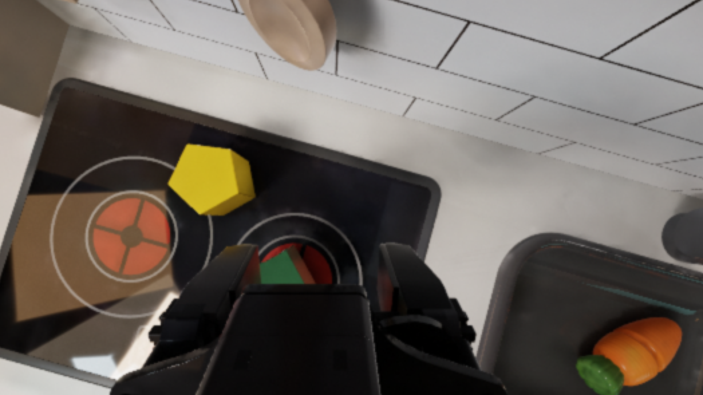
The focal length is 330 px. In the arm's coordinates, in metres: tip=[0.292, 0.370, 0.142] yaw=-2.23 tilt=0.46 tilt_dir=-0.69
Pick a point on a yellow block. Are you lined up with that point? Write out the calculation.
Yellow block: pixel (228, 189)
Spot straight below the gripper: (324, 246)
Error right in the image ≈ -0.052 m
Error up in the image ≈ 0.036 m
Image right, in the arm's axes = (cos(yaw), sin(yaw)) = (cos(-2.23), sin(-2.23)) = (-0.612, -0.790)
Image up, in the arm's axes = (-sin(yaw), cos(yaw)) = (0.790, -0.612)
Move = error right * image right + error up * image up = -0.052 * (-0.612, -0.790) + 0.036 * (0.790, -0.612) = (0.060, 0.019) m
Goal = tip + move = (0.292, 0.370) + (0.060, 0.019) = (0.352, 0.389) m
Length of the move = sqrt(0.060^2 + 0.019^2) = 0.063 m
Lined up (within 0.02 m)? 0.063 >= 0.02, so no
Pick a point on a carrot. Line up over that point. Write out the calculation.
Carrot: pixel (664, 343)
Spot straight below the gripper: (324, 246)
Error right in the image ≈ 0.260 m
Error up in the image ≈ -0.078 m
Image right, in the arm's axes = (cos(yaw), sin(yaw)) = (cos(-2.23), sin(-2.23)) = (-0.612, -0.790)
Image up, in the arm's axes = (-sin(yaw), cos(yaw)) = (0.790, -0.612)
Move = error right * image right + error up * image up = 0.260 * (-0.612, -0.790) + (-0.078) * (0.790, -0.612) = (-0.221, -0.158) m
Goal = tip + move = (0.292, 0.370) + (-0.221, -0.158) = (0.071, 0.212) m
Length of the move = sqrt((-0.221)^2 + (-0.158)^2) = 0.272 m
Lined up already (within 0.02 m)? 0.272 >= 0.02, so no
